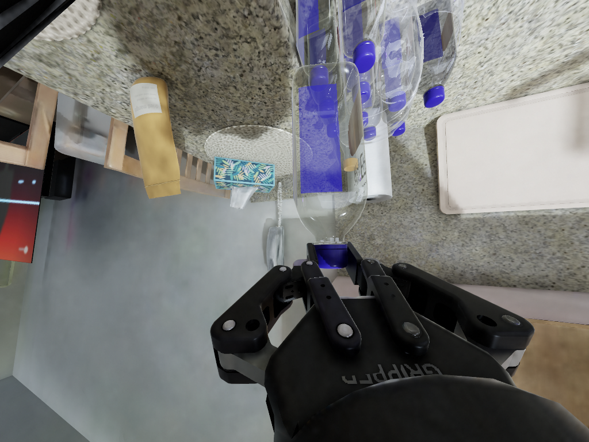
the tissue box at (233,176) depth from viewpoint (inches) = 26
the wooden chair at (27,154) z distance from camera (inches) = 20
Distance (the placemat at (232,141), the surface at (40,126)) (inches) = 22
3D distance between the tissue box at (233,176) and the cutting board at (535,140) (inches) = 38
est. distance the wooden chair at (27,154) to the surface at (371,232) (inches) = 44
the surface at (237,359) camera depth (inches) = 3
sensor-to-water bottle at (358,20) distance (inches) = 9
